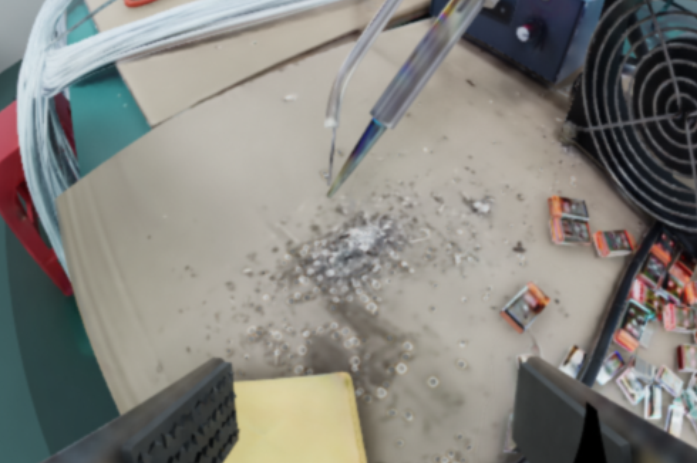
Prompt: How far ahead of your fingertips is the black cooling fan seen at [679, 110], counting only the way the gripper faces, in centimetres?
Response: Roughly 2.4 centimetres.

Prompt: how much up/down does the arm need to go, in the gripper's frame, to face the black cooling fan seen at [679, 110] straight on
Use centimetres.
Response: That's 9.5 centimetres up, gripper frame.

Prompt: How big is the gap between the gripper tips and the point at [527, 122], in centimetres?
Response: 17.6 centimetres away.

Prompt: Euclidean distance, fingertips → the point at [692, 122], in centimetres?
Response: 16.7 centimetres away.

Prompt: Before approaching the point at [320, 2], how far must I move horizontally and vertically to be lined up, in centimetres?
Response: Just 3.9 centimetres to the left and 21.4 centimetres up.

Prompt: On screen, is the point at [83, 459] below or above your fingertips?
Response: The point at [83, 459] appears below the fingertips in the image.

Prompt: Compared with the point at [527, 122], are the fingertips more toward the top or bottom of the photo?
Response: The fingertips are nearer the bottom of the photo than the point at [527, 122].

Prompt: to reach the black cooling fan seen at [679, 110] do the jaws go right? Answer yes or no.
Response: yes

